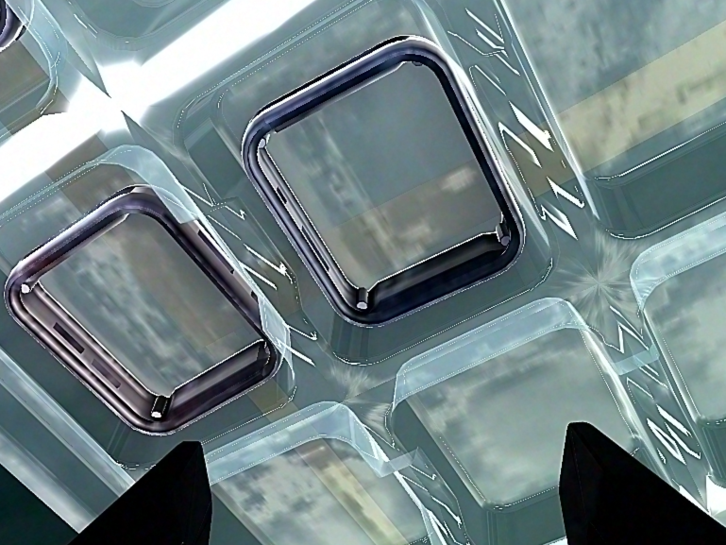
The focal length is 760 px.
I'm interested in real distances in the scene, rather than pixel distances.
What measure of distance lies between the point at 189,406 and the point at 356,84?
0.08m

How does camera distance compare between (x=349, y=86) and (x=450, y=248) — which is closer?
(x=349, y=86)

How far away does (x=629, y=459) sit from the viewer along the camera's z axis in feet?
0.31

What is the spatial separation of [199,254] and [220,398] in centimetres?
3.6

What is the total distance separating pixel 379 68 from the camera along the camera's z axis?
132mm

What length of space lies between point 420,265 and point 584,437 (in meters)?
0.07

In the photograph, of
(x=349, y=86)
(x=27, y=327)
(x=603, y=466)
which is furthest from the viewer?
(x=27, y=327)

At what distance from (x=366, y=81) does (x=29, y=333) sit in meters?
0.09

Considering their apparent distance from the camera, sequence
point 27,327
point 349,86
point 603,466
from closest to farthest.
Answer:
point 603,466 < point 349,86 < point 27,327

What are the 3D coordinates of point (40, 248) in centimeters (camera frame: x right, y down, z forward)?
(-6.4, -0.5, 15.1)

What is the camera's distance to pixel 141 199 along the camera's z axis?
0.472 feet

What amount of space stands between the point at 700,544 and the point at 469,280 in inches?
3.30

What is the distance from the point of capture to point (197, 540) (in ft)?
0.35

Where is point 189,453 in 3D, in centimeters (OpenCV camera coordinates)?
(-2.4, 2.6, 10.6)

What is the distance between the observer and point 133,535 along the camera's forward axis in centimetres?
8.3

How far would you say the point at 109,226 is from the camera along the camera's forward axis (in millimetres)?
148

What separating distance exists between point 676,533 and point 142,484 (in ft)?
0.21

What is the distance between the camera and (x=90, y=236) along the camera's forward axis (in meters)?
0.15

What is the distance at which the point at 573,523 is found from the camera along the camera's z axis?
0.351ft

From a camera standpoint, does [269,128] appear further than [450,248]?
No

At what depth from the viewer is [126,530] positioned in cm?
8.4

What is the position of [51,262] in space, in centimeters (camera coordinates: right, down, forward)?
(-6.1, -0.2, 15.0)
